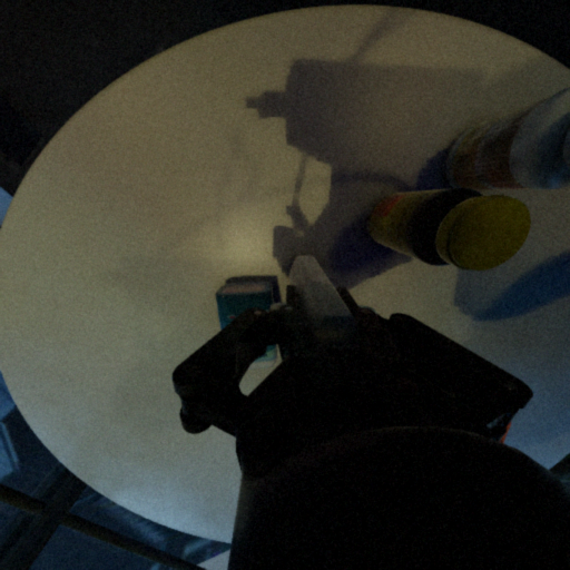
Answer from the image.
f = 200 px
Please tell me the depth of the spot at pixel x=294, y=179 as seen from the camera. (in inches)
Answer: 7.5 in
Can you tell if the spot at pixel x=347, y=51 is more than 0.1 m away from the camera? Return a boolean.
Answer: true
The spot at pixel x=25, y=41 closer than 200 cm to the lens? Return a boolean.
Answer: true
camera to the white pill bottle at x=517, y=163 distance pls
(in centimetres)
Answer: 13.2 cm
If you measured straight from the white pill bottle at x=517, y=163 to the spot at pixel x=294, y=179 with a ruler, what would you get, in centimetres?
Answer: 15.4 cm
